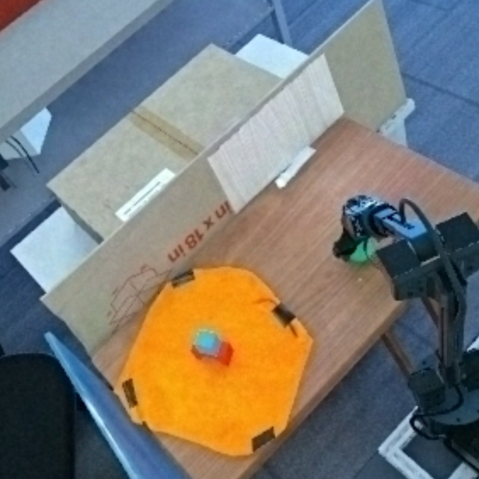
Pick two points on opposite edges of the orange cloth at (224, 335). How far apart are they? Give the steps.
Actual size ~ 29.3 cm
Opposite edges: (189, 439), (247, 270)
Apparent size = sqrt((247 - 189)**2 + (439 - 270)**2) = 179 px
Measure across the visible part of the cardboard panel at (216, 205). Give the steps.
Actual size ~ 82.2 cm
Opposite edges: (74, 334), (393, 47)
Apparent size = sqrt((393 - 74)**2 + (334 - 47)**2) = 429 px
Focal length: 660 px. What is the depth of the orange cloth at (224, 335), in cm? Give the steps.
Distance from the camera = focal length * actual size / apparent size = 660 * 29.3 / 179 = 108.0 cm
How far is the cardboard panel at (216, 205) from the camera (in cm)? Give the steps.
Distance from the camera = focal length * actual size / apparent size = 660 * 82.2 / 429 = 126.5 cm
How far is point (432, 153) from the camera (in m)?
2.03
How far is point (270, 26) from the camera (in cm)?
266.3
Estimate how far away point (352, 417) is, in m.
1.63
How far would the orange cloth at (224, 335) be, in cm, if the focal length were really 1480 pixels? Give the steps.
Distance from the camera = focal length * actual size / apparent size = 1480 * 29.3 / 179 = 242.3 cm
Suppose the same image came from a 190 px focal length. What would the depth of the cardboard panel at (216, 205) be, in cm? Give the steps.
Distance from the camera = focal length * actual size / apparent size = 190 * 82.2 / 429 = 36.4 cm
